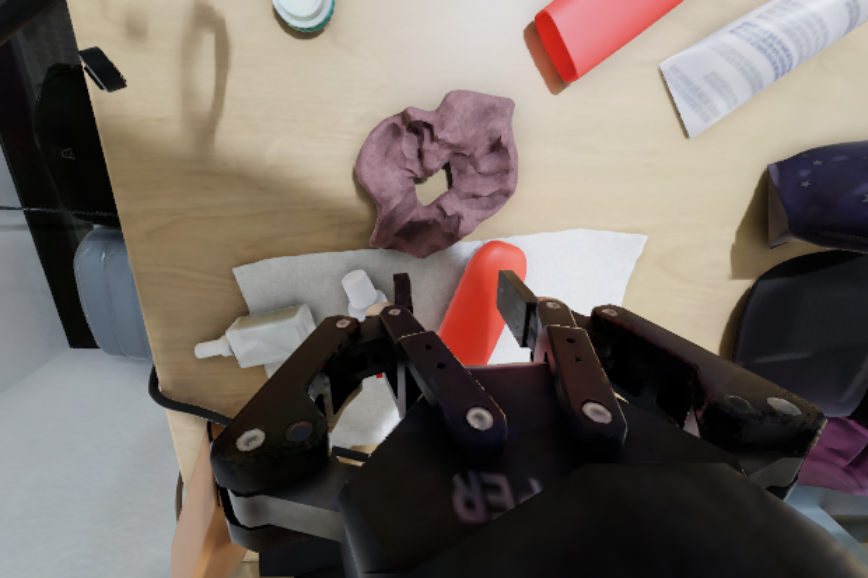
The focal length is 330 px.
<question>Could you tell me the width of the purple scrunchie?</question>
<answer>about 92 millimetres</answer>
